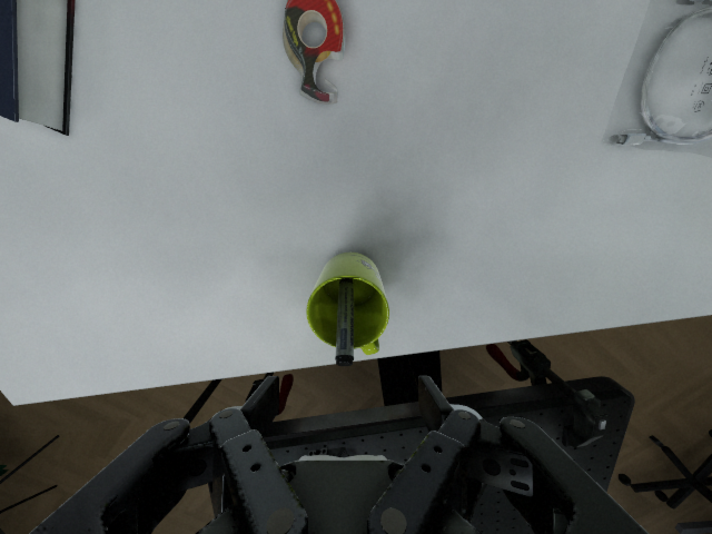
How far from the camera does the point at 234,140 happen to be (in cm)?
26.2

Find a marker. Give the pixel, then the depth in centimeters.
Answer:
(345, 344), 22.4 centimeters

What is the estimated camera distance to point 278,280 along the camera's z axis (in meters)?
0.318

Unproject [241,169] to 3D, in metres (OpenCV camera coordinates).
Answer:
(-0.138, -0.118, 0.272)

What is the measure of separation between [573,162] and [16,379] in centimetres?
89.1

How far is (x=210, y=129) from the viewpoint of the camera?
25.8cm

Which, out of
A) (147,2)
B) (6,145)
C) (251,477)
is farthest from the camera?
(6,145)

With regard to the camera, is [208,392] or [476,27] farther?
[208,392]

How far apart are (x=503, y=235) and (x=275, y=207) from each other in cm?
30.0

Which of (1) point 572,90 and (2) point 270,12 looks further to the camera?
(1) point 572,90

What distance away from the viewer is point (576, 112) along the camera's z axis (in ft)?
0.830

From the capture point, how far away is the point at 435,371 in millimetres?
716

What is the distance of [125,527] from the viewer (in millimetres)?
65

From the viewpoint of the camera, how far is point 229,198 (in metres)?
0.282

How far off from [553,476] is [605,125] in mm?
372

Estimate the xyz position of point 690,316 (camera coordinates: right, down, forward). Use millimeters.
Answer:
(500, 74, 336)

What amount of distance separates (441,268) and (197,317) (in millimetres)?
364

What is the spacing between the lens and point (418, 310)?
333mm
